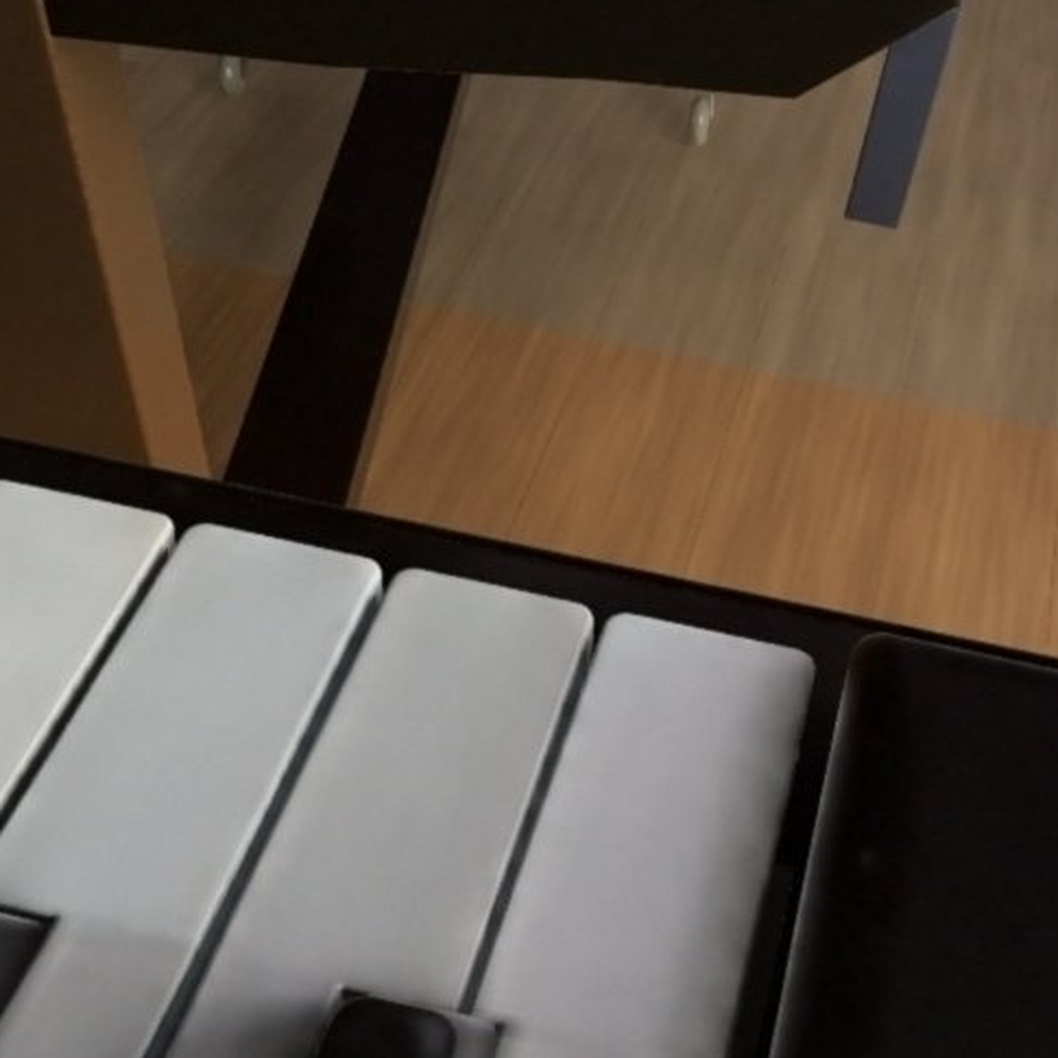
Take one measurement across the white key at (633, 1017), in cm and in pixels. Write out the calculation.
Real span ~ 2.3 cm
Endpoints: (477, 982), (734, 1040)
Apparent span = sqrt((734 - 477)**2 + (1040 - 982)**2) = 263 px
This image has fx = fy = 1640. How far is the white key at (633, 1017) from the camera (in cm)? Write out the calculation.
Depth = focal length * real span / apparent span = 1640 * 2.3 / 263 = 14.3 cm
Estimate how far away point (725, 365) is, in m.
1.423
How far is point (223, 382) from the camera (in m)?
1.345
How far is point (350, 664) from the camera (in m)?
0.172
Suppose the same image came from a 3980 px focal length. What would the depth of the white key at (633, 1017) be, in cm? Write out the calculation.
Depth = focal length * real span / apparent span = 3980 * 2.3 / 263 = 34.8 cm
